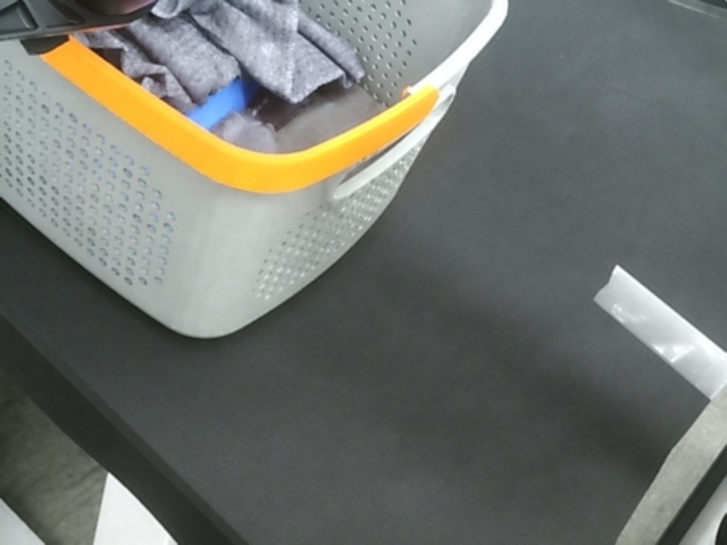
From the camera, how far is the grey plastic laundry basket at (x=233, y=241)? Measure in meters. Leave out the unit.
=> 0.584
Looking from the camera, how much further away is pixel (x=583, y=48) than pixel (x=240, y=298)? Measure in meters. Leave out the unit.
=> 0.345
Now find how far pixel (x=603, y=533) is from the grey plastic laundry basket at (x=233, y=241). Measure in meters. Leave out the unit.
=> 0.312
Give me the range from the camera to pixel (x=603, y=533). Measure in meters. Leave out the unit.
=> 0.682
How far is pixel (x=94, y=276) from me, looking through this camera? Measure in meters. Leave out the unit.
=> 0.687
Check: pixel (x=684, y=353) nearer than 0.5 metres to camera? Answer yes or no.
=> No.
